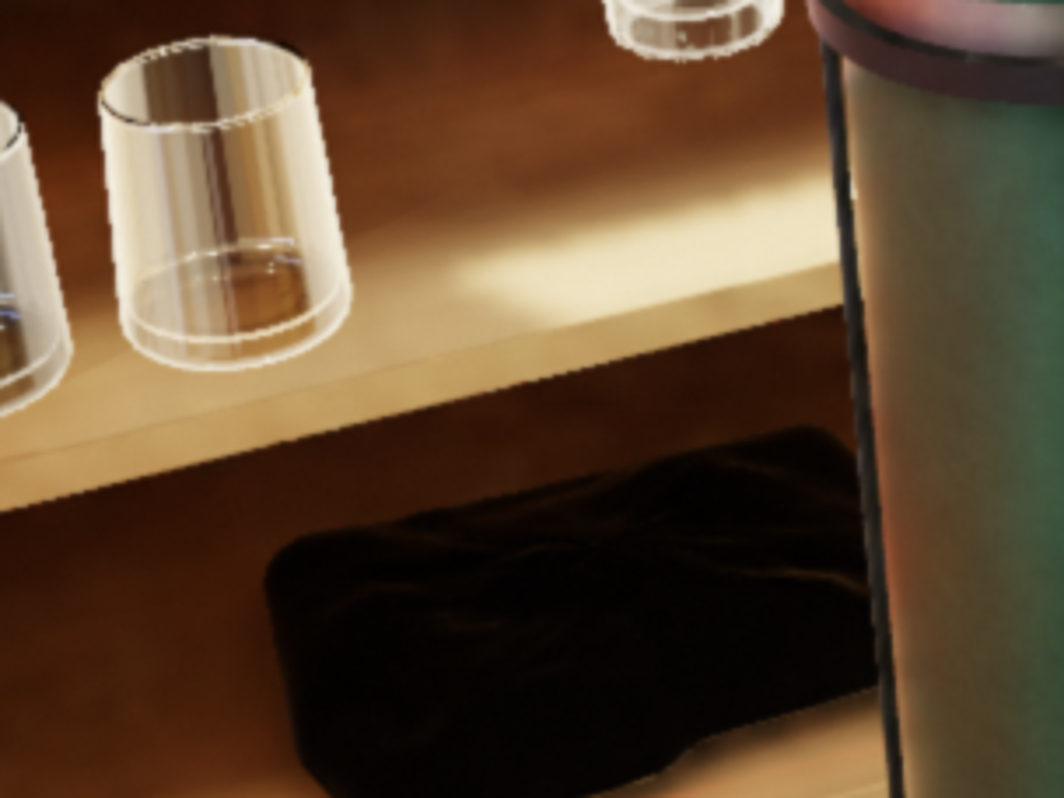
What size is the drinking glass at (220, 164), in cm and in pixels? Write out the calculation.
Physical size ≈ 11.4 cm
Endpoints: (208, 38), (241, 367)
Apparent size = √((241 - 208)² + (367 - 38)²) = 331 px
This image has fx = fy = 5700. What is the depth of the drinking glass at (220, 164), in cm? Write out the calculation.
Depth = focal length × physical size / apparent size = 5700 × 11.4 / 331 = 196.3 cm
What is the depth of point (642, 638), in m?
2.053
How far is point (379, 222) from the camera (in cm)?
197.8
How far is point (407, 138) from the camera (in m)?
2.036
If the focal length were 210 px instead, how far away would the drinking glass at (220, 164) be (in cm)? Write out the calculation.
Depth = focal length × physical size / apparent size = 210 × 11.4 / 331 = 7.2 cm
